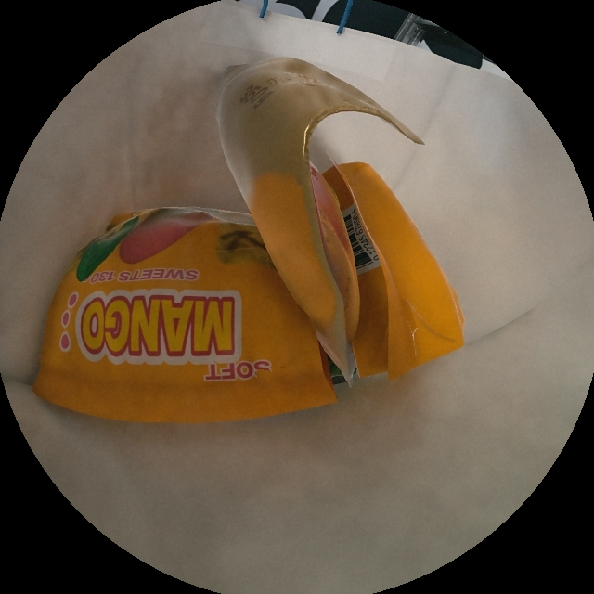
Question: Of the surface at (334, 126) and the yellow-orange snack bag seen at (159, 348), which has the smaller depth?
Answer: the yellow-orange snack bag seen at (159, 348)

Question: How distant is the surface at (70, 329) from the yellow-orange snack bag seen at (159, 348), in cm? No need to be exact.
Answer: 4 centimeters

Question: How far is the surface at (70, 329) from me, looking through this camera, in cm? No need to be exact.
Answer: 5 centimeters

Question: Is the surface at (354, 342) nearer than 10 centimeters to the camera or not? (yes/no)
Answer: yes

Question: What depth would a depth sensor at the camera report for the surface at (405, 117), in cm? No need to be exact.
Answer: 11 centimeters

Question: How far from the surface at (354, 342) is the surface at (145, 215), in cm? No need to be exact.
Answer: 13 centimeters

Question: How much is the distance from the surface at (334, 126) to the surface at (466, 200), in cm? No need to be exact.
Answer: 13 centimeters

